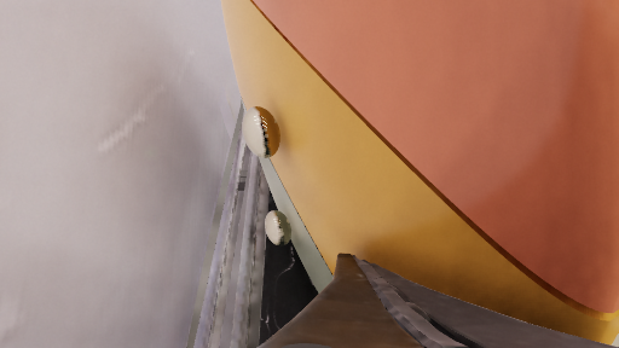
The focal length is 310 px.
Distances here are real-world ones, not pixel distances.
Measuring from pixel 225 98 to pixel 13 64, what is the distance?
10.86 inches

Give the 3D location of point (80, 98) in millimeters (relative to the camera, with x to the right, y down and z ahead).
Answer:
(-108, -36, 147)

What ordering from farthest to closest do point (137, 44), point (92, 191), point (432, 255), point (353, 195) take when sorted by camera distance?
point (137, 44), point (92, 191), point (353, 195), point (432, 255)

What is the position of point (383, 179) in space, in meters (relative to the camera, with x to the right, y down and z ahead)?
(0.017, 0.001, 0.070)

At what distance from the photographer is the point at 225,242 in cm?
29.4

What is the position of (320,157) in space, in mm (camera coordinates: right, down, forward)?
(4, -5, 100)

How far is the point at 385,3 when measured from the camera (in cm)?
5.2

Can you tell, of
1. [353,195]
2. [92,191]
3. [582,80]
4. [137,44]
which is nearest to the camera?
[582,80]

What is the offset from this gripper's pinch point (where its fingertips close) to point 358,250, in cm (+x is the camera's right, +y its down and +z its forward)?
(0.1, 0.0, 0.5)

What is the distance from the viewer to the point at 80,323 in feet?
0.456

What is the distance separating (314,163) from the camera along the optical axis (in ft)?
0.350

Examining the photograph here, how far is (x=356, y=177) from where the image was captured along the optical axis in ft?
0.267

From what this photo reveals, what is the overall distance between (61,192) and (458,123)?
15.5cm

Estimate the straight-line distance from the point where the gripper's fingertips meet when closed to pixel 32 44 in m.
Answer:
0.147

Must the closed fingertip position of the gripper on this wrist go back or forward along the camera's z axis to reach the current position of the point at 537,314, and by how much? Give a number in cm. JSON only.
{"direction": "back", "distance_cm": 4.5}

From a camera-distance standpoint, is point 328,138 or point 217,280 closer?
point 328,138

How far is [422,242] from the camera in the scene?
0.211 feet

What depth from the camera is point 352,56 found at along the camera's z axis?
2.58 inches

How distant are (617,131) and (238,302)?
9.25 inches

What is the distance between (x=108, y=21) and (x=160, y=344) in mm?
200

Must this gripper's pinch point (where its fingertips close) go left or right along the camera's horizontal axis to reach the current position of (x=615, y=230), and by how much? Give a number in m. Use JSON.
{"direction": "right", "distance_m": 0.022}

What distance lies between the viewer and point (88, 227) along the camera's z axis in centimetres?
14.8

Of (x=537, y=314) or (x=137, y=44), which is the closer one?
(x=537, y=314)

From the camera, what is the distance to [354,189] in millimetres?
84

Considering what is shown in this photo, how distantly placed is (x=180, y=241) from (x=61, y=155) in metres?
0.130

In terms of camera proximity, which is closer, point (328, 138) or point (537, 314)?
point (537, 314)

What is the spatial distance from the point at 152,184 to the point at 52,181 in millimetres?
80
